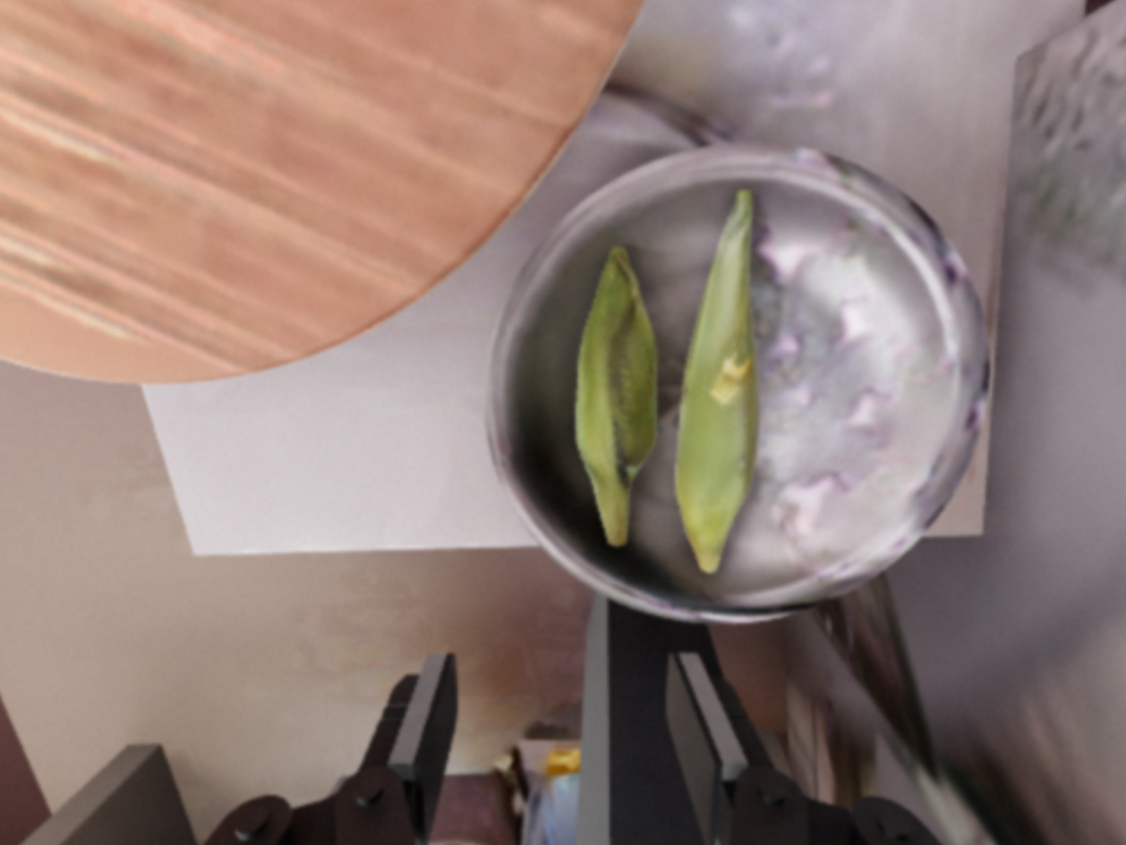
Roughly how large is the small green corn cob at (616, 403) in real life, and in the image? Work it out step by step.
Real size ≈ 18.4 cm
Edge pixels: (616, 246), (616, 545)
Apparent size = 545 - 246 = 299 px
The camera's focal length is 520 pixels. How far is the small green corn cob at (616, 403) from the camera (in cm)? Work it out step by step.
Depth = focal length · real size / apparent size = 520 · 18.4 / 299 = 32.0 cm
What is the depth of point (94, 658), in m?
1.03
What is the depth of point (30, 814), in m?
1.20
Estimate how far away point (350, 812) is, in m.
0.09
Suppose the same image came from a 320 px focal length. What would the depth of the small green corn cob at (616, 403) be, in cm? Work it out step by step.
Depth = focal length · real size / apparent size = 320 · 18.4 / 299 = 19.7 cm
